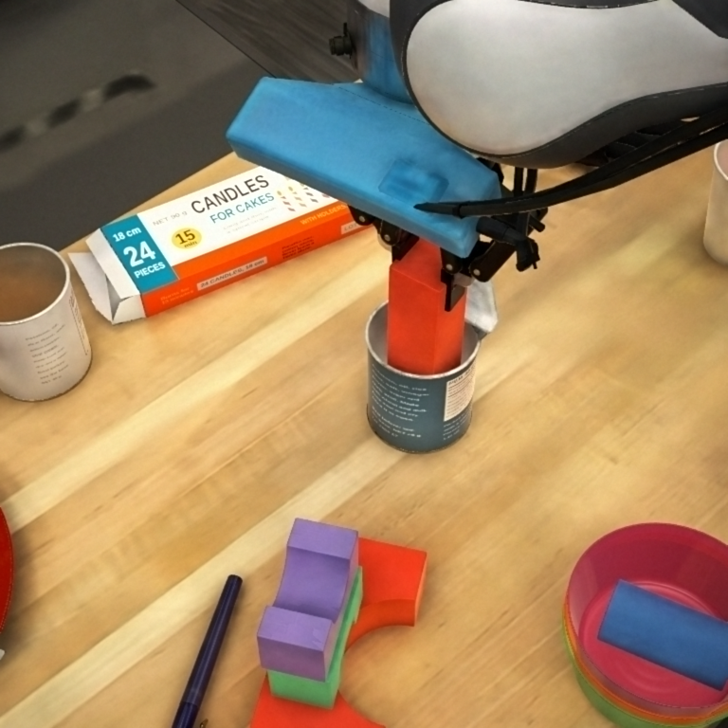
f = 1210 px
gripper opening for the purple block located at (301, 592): 3.9 centimeters
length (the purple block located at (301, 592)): 8.5 centimeters
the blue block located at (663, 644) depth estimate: 69.1 centimeters
